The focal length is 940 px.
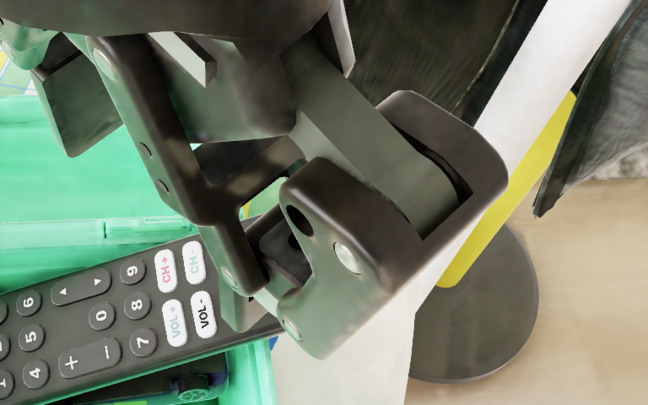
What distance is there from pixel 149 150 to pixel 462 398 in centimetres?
128.9

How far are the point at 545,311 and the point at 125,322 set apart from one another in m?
1.294

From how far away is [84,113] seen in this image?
0.778ft

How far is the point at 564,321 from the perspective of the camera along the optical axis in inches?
58.83

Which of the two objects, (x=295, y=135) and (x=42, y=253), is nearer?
(x=295, y=135)

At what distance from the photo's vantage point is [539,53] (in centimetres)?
54.7

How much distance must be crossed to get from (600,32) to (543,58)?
0.037 m

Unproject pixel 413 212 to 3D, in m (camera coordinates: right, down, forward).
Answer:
(0.013, 0.001, 0.133)

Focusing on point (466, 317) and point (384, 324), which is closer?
point (384, 324)

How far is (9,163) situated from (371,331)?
0.487 feet

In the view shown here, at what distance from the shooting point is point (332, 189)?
5.35 inches

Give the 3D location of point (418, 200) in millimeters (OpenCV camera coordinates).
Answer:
(13, 0, 134)

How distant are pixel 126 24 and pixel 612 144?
58.5cm

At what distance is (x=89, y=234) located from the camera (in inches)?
11.23

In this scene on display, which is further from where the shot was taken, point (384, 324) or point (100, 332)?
point (384, 324)

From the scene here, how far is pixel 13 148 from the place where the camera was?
345 millimetres

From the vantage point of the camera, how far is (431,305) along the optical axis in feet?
4.618

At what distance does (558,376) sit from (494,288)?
16.4 centimetres

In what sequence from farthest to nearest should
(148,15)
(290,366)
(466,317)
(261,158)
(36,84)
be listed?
(466,317)
(290,366)
(36,84)
(261,158)
(148,15)

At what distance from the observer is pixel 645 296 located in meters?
1.551

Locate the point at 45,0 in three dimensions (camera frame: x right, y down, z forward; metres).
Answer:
(-0.033, -0.024, 0.111)

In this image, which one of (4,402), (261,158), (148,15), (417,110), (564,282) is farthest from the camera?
(564,282)

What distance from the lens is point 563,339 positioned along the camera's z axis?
147.7 centimetres
